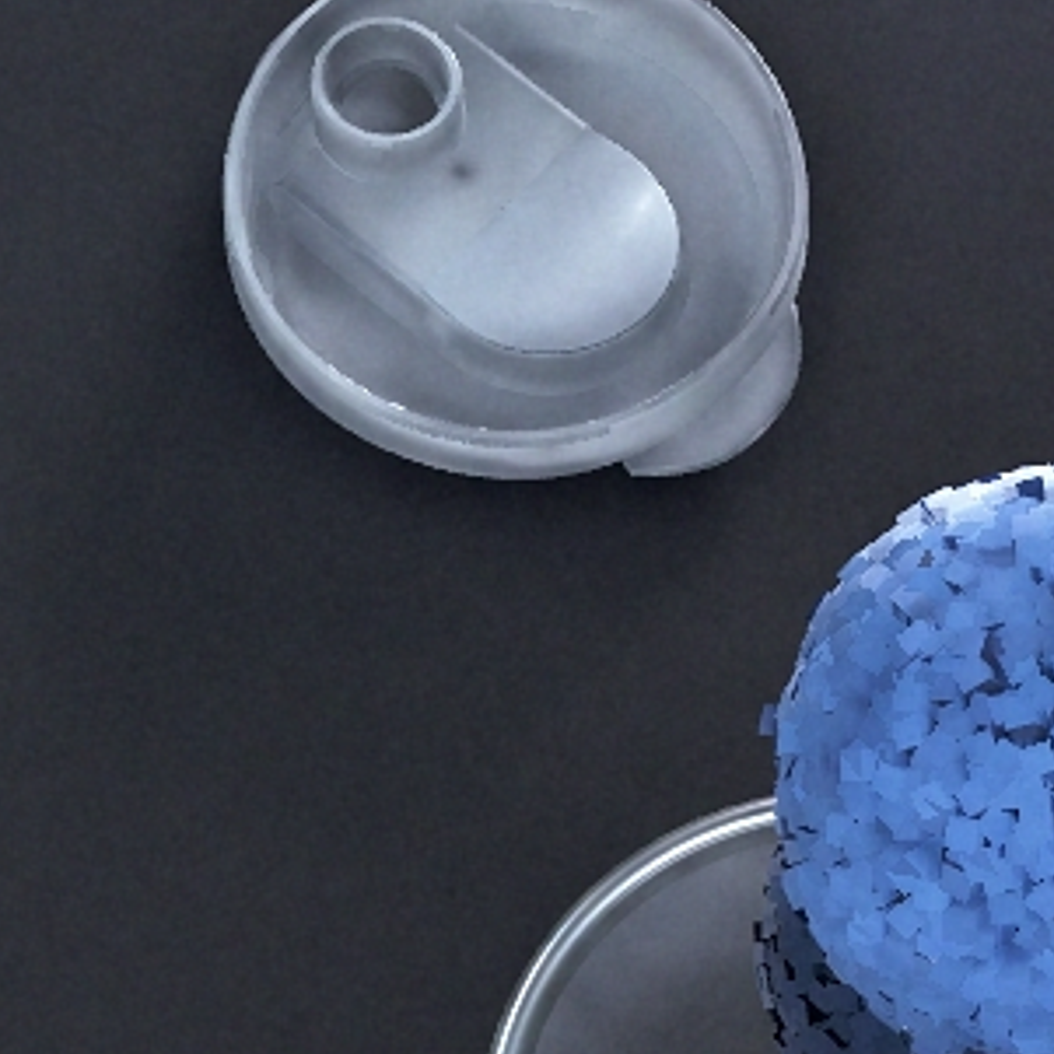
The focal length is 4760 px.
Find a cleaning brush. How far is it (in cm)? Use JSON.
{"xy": [1052, 870], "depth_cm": 41.9}
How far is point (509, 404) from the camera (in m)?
0.70
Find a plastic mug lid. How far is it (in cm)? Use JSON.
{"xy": [491, 201], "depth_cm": 70.6}
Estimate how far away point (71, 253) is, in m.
0.72
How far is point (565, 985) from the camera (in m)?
0.53
